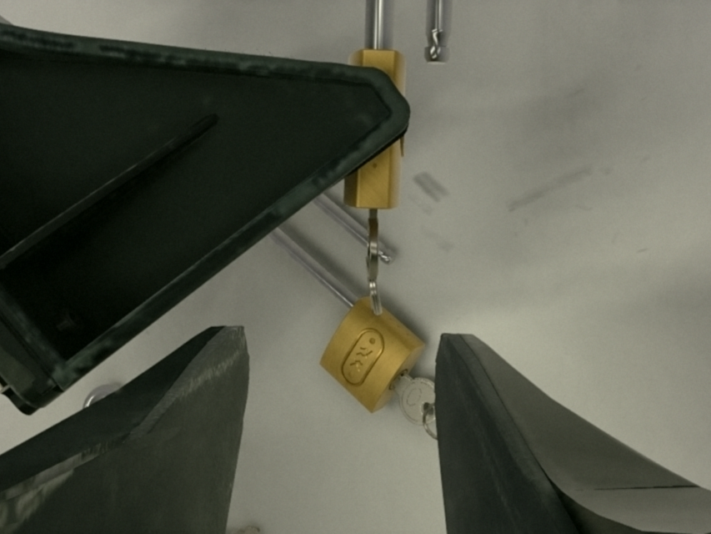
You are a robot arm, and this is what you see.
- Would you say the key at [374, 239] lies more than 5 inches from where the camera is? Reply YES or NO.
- YES
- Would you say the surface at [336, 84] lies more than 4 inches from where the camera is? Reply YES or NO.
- YES
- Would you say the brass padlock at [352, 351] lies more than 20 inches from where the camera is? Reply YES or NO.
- NO
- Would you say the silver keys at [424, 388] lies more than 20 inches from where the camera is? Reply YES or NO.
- NO
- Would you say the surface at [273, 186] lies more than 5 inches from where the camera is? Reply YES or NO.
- YES
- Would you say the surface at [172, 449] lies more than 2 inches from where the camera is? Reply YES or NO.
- YES
